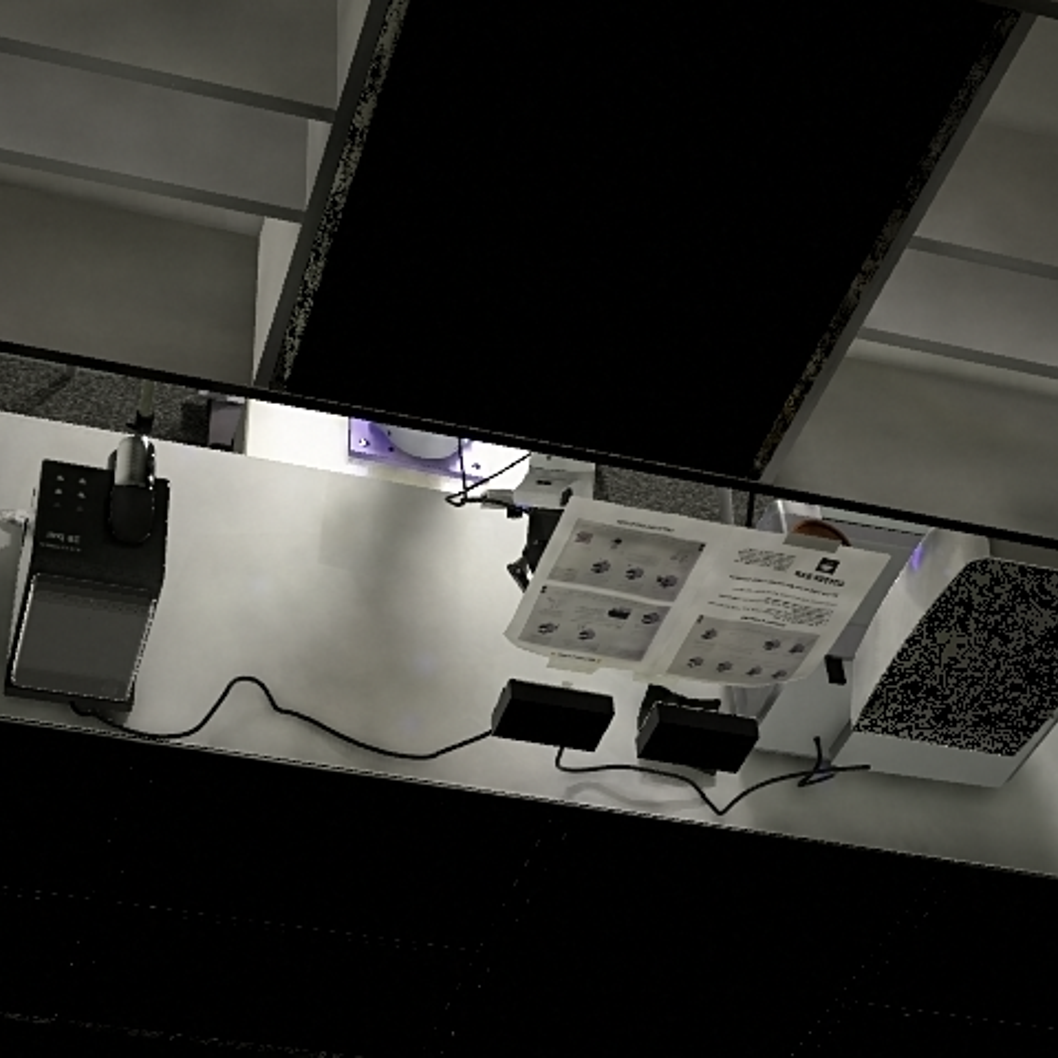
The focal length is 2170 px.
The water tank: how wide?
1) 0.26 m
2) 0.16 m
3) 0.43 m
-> 2) 0.16 m
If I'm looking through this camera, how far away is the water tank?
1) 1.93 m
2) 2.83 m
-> 2) 2.83 m
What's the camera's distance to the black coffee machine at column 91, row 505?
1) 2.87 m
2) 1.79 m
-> 1) 2.87 m
